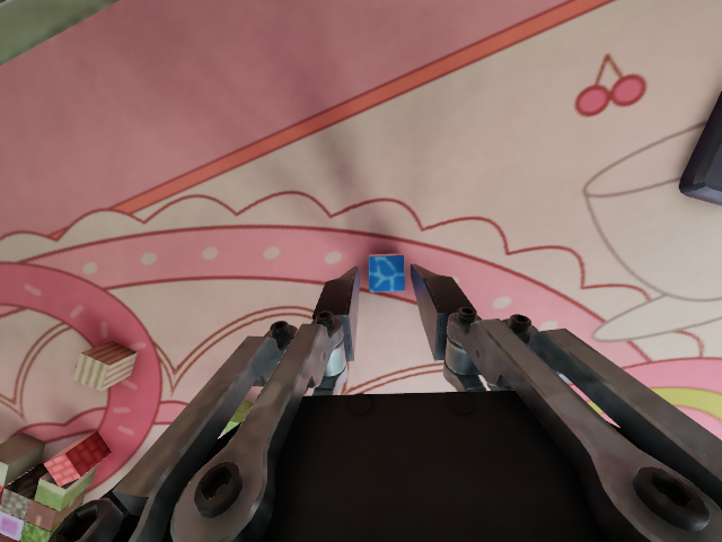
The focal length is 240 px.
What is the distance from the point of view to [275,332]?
0.067 m

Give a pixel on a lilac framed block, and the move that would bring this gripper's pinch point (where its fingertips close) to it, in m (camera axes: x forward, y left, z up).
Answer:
(14, 530), offset (0.035, 0.262, -0.186)

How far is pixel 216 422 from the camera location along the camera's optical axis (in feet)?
0.136

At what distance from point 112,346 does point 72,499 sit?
4.78 inches

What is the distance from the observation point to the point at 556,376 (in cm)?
4.3

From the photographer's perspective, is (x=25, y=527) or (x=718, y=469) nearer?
(x=718, y=469)

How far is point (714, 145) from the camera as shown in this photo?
0.407 ft

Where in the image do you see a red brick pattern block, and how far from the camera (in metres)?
(79, 452), 0.167 metres

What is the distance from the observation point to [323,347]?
62mm

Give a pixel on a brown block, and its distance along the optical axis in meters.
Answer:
(40, 514), 0.169 meters

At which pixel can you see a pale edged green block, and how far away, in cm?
(45, 484), 16.5 cm

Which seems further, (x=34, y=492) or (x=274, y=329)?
(x=34, y=492)

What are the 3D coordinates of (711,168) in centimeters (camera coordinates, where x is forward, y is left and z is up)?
(12.4, -18.2, 5.3)

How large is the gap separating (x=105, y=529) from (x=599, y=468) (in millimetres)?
58

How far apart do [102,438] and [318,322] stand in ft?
0.783

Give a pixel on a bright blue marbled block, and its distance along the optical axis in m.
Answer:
(388, 277), 0.133 m

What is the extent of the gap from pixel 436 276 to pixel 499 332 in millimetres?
51

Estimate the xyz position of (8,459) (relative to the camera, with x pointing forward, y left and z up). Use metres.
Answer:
(0.167, 0.246, -0.131)

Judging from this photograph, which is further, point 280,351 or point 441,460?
point 280,351

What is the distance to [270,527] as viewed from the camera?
0.105 feet

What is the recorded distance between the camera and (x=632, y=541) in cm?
2.6

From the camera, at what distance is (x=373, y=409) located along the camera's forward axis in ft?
0.152
